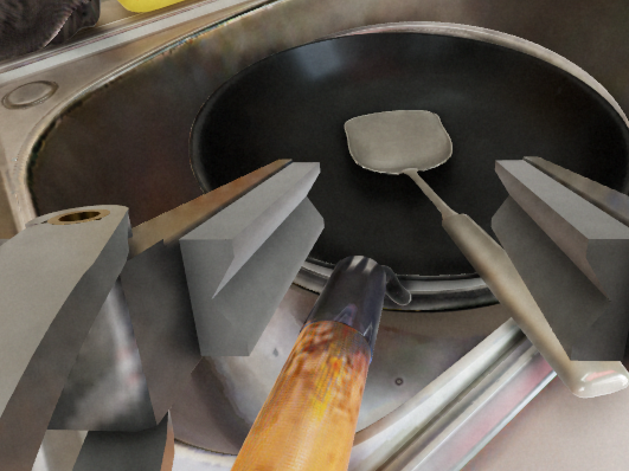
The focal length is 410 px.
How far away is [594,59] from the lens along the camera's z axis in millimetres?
391

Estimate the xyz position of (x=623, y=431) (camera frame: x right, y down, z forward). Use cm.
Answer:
(10.7, 6.7, 12.6)

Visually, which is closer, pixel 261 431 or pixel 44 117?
pixel 261 431

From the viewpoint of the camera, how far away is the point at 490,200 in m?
0.337

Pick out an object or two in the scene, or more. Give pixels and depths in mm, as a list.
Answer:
- metal spatula (389,146): 394 mm

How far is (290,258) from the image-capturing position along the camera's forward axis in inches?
3.61

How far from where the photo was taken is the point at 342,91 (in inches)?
17.03

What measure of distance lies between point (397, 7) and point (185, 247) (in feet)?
1.538

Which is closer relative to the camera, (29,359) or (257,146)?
(29,359)

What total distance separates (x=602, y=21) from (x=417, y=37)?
0.617 ft

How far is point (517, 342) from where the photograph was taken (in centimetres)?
15.8

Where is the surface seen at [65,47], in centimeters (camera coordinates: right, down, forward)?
(-18.5, -14.8, 36.0)

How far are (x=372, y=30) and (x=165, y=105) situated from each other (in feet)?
0.724

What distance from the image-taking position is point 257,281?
77 millimetres

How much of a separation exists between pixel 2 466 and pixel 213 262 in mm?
42

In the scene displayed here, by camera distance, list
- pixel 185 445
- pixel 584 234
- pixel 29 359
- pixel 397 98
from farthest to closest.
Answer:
pixel 397 98 > pixel 185 445 > pixel 584 234 > pixel 29 359

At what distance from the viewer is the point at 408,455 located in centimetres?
14.1

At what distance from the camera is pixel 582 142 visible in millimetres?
309
